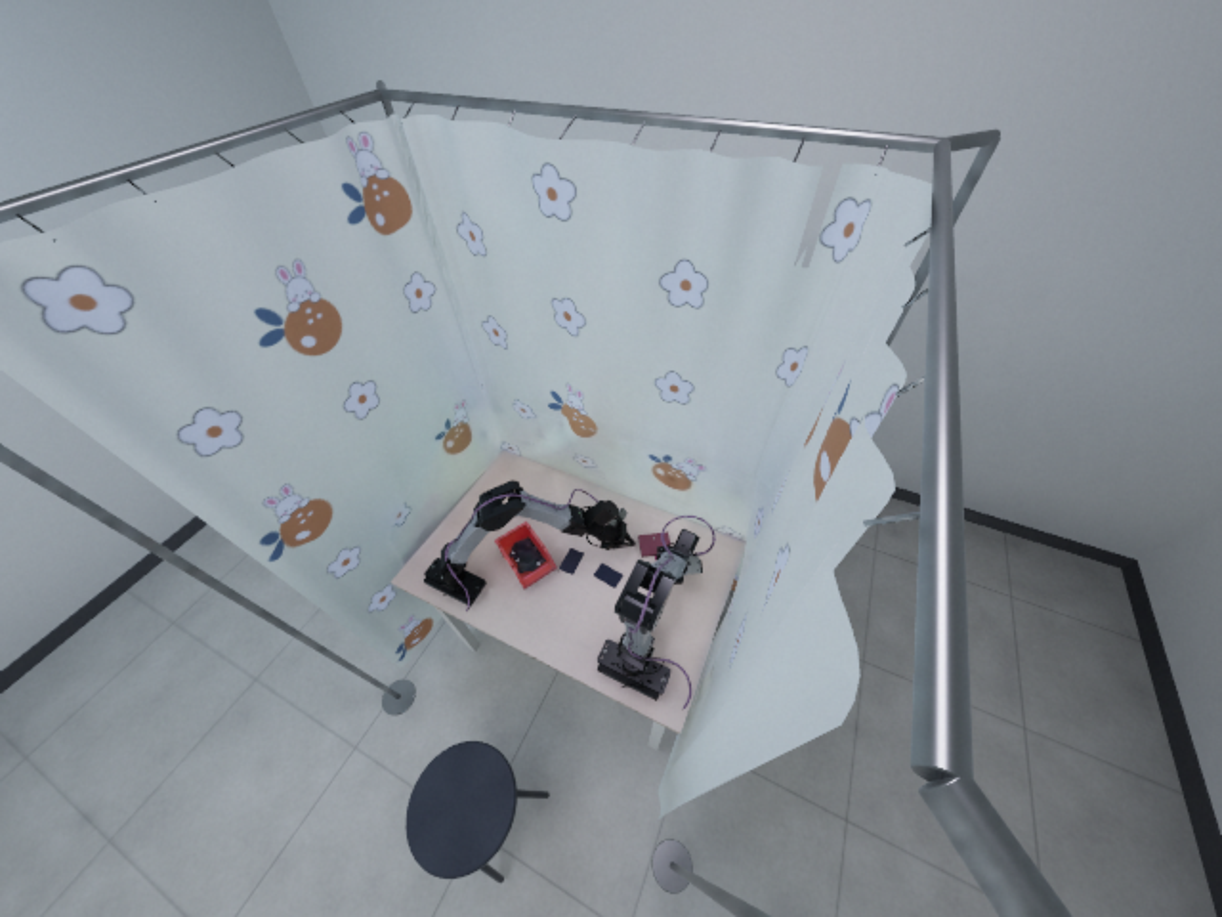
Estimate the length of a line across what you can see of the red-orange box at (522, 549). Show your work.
Physical size ≈ 19.4 cm
Opposite edges: (509, 529), (541, 578)
Apparent size = √((541 − 509)² + (578 − 529)²) = 59 px
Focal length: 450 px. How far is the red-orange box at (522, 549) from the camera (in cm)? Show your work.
Depth = focal length × physical size / apparent size = 450 × 19.4 / 59 = 148.0 cm
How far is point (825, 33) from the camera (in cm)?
136.6
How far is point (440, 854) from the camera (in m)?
1.232
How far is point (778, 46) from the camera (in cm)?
143.3
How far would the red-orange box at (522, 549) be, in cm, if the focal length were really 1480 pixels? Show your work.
Depth = focal length × physical size / apparent size = 1480 × 19.4 / 59 = 486.6 cm
